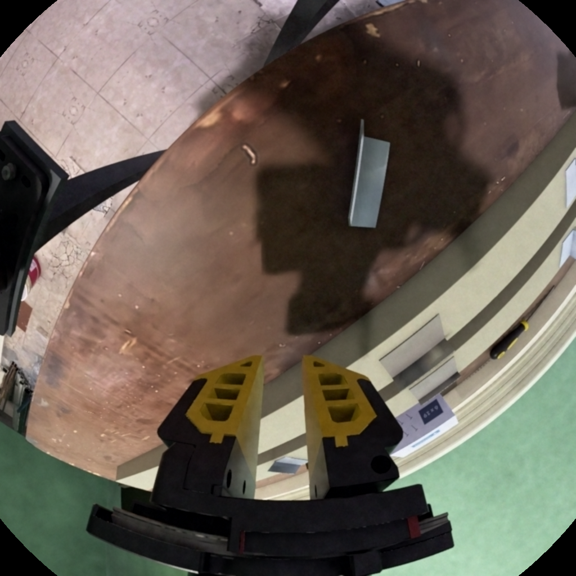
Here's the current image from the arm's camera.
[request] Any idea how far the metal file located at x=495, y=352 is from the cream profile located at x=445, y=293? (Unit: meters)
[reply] 0.329 m
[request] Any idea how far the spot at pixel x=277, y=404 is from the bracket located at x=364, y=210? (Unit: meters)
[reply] 0.192 m
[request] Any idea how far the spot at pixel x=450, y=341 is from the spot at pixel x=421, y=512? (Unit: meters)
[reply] 0.275 m
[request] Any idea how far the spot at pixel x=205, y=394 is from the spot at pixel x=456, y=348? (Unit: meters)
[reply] 0.283 m
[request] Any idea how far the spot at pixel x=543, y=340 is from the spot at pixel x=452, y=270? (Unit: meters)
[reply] 0.460 m
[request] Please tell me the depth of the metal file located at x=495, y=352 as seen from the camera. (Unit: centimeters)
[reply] 35.3 cm
